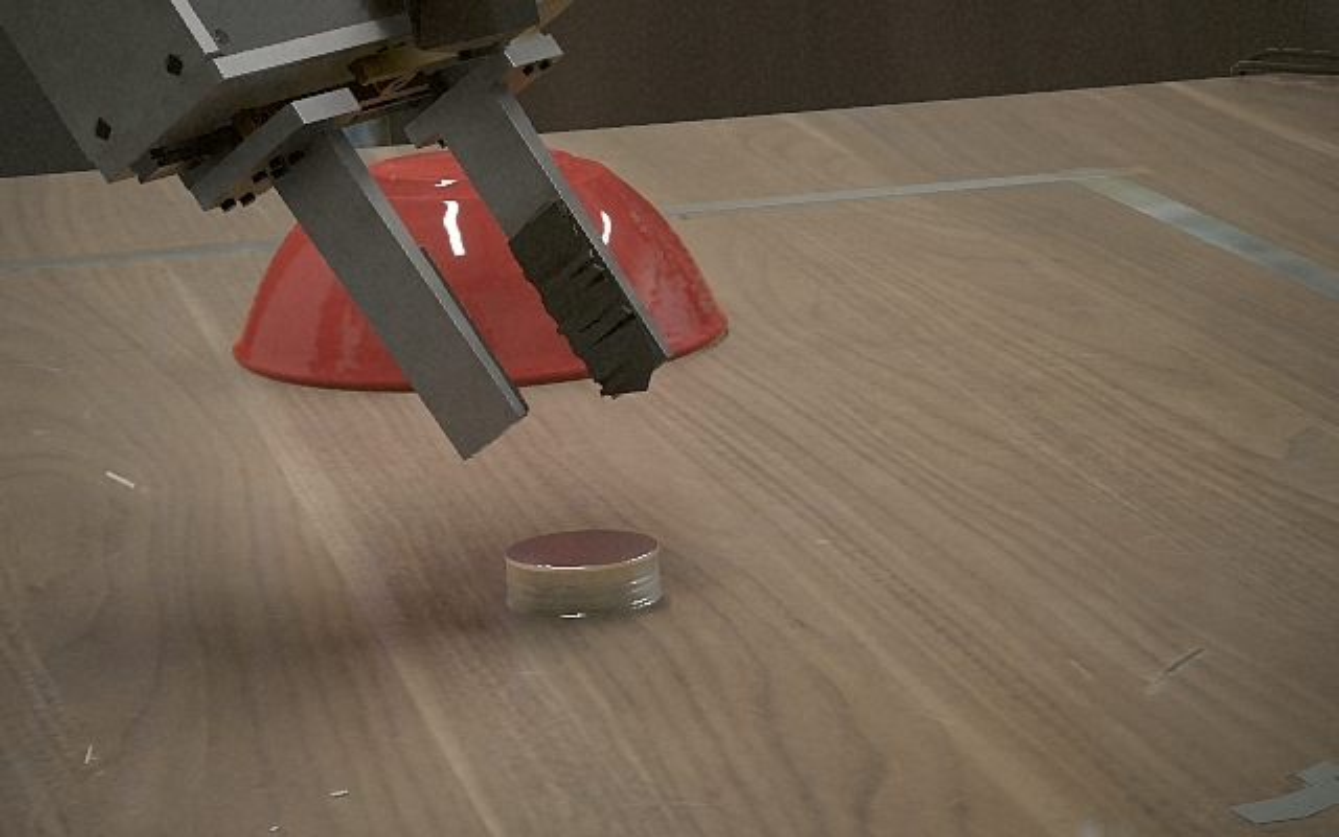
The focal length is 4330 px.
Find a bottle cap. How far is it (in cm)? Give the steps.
Position in the image: (557, 559)
Opposite edges: (508, 573), (659, 573)
Size in the image = 659 - 508 = 151 px
Actual size ≈ 3.6 cm
Depth = focal length × actual size / size in the image = 4330 × 3.6 / 151 = 103.2 cm
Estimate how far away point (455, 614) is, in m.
1.054
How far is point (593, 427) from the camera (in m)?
1.251
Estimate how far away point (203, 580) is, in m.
1.100
